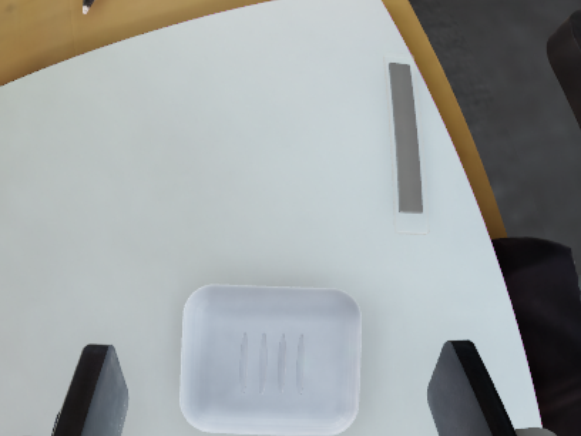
Question: What distance is the spot at x=373, y=355 from the camera at? Reply in plain English.
Answer: About 13.8 centimeters.

Question: Determine whether the spot at x=234, y=419 is positioned farther from the camera than the spot at x=6, y=116.
Answer: No

Question: need distance the spot at x=241, y=123 to the spot at x=311, y=22
Reply in plain English.
Answer: My estimate is 5.2 centimeters.

Question: what depth is the spot at x=241, y=123 at
Reply in plain English.
Answer: It's roughly 15.4 centimeters from the lens.

Question: distance camera the spot at x=14, y=278
Reply in plain English.
Answer: It's 13.5 centimeters away.

Question: Which is at a greater distance from the camera, the spot at x=311, y=22 or the spot at x=204, y=421? Reply in plain English.
Answer: The spot at x=311, y=22, it's more distant.

Question: Tell me the distance between the spot at x=6, y=116 and the spot at x=204, y=421. Reply in plain English.
Answer: Around 13.4 centimeters, point to point.

